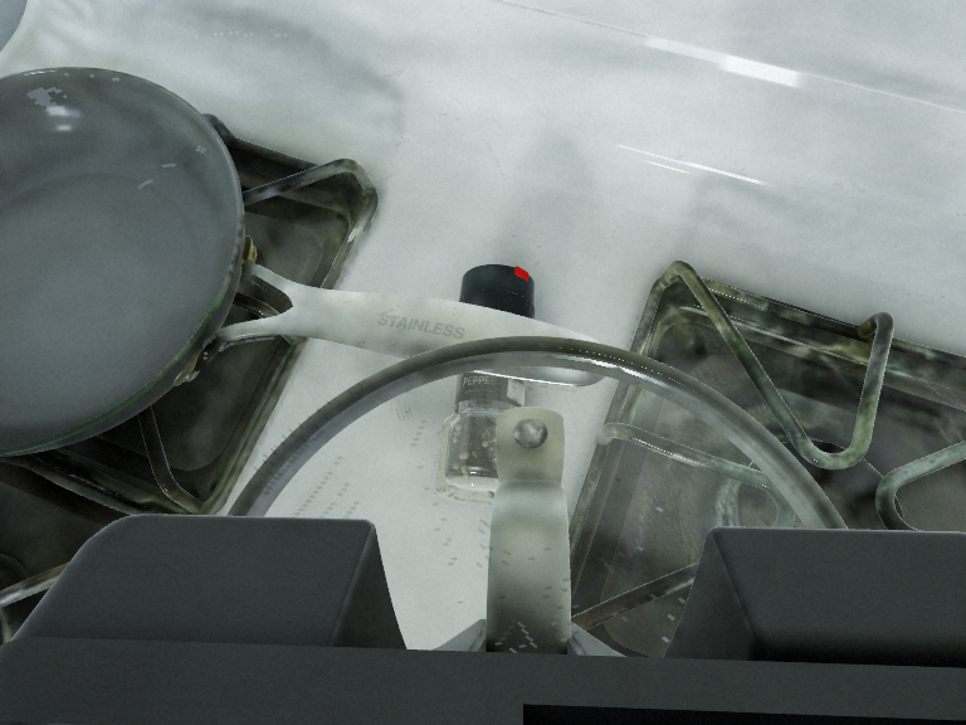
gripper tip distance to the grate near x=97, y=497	12 inches
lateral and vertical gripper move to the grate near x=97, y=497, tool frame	8 inches left, then 5 inches down
